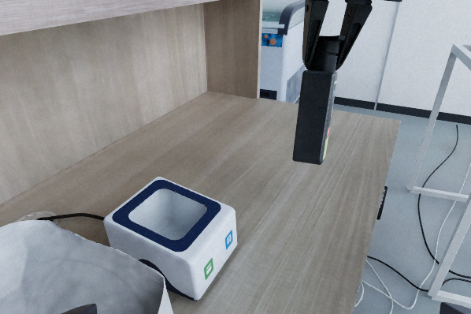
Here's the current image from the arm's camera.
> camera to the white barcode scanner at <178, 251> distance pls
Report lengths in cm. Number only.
32.3
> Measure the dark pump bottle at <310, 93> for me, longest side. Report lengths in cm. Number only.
10.0
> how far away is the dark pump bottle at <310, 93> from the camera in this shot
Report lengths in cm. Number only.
36.1
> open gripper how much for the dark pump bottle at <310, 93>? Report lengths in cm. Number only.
3.8
